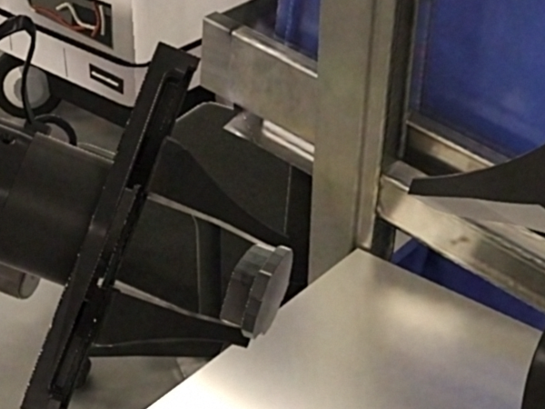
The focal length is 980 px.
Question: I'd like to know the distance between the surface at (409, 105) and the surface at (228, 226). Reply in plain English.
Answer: I get 1.5 feet.

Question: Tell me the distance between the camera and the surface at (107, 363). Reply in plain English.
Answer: The camera is 6.1 feet from the surface at (107, 363).

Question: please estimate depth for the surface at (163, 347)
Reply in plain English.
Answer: It's about 5.7 feet away.

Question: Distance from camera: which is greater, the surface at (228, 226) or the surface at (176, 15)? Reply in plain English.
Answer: I think the surface at (176, 15).

